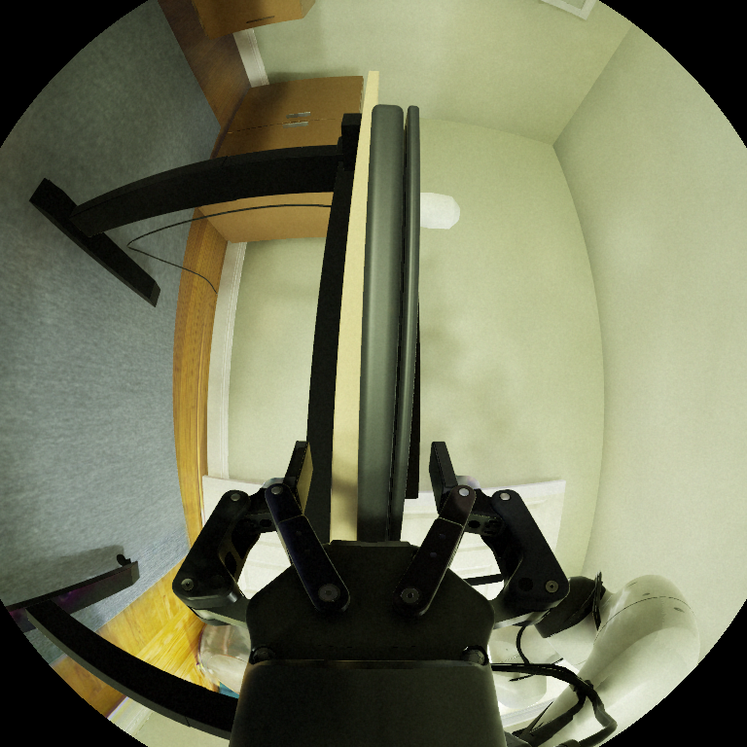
[request] is it lined up with the point at (325, 405) within 4.6 cm or not
Yes or no?
[reply] no
[request] Give me the fingertip distance to the point at (324, 427).
[reply] 17.3 cm
[request] What's the approach-axis offset to the point at (325, 405) from the fingertips?
[reply] 15.9 cm
